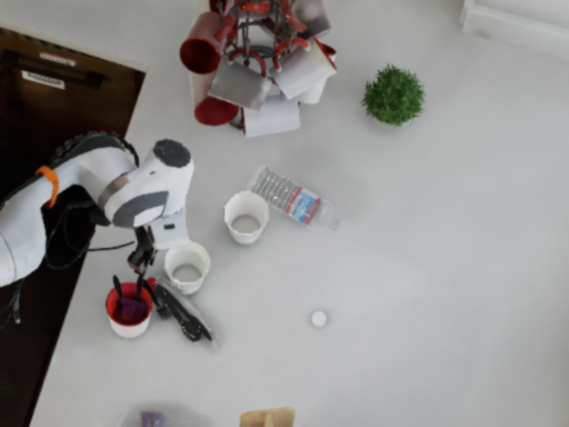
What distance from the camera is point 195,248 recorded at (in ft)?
13.601

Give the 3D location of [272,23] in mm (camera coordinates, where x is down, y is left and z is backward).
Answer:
(-370, 23, -4191)

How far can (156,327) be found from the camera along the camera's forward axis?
4.184 m

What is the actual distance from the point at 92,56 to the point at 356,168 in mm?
594

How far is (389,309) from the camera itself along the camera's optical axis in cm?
421.3

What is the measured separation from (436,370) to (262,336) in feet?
1.128

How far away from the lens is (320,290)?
4.221 m

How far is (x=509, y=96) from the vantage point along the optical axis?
14.352ft

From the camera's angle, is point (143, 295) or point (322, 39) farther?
point (322, 39)

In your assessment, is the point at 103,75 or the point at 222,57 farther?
the point at 103,75

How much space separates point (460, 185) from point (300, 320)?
0.431 metres

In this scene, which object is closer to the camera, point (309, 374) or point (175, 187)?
point (175, 187)

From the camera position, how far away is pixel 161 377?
415.1 cm

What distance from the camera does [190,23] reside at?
440.3cm

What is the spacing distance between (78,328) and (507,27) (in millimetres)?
1054

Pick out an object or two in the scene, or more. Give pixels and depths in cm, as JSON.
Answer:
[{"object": "dark brown panel", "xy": [106, 71], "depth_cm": 445.6}, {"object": "plastic water bottle", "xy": [308, 202], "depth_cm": 421.4}, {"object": "white mug", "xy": [136, 329], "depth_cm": 411.0}, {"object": "wrapped black cutlery", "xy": [198, 324], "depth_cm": 416.8}]

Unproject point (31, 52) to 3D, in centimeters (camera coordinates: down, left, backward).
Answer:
(-33.4, 52.6, -446.9)

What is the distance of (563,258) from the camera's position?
426.2 cm
